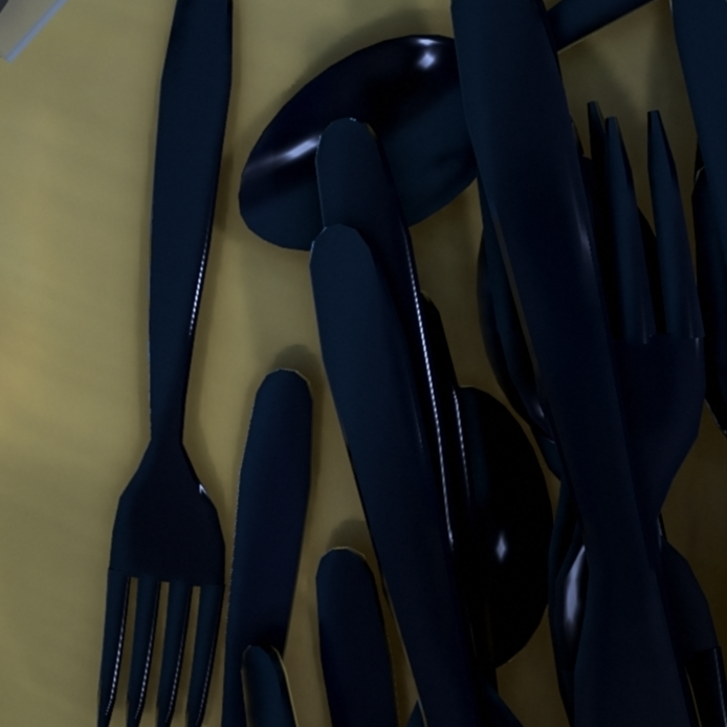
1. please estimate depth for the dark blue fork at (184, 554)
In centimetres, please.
Approximately 20.9 centimetres.
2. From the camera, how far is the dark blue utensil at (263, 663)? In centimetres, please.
Approximately 19.8 centimetres.
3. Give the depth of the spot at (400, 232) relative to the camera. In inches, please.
Approximately 6.9 inches.
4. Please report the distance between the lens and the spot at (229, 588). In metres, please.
Approximately 0.207 metres.
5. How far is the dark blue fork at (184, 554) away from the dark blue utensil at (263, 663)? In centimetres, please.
Approximately 2.6 centimetres.
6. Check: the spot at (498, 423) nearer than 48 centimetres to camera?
Yes.
